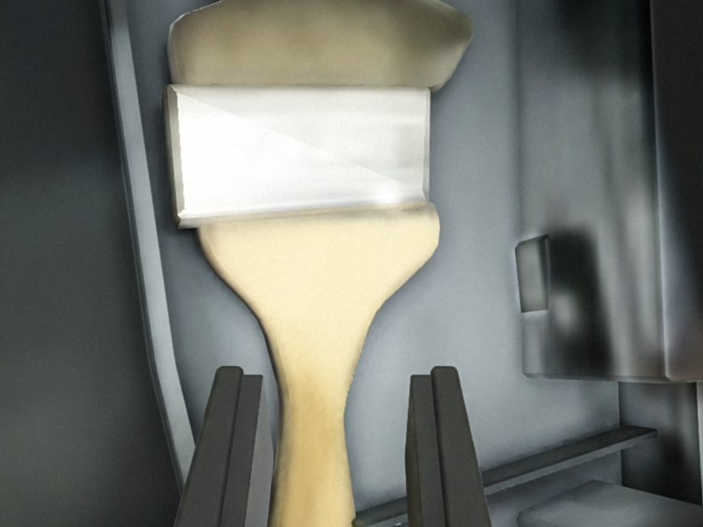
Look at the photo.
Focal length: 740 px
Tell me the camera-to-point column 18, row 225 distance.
~16.8 cm

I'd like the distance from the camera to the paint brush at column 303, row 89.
~17.1 cm

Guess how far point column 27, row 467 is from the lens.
~16.2 cm

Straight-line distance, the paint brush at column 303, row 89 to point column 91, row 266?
~6.4 cm

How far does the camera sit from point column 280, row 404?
~17.7 cm

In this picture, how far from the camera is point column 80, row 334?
~16.9 cm

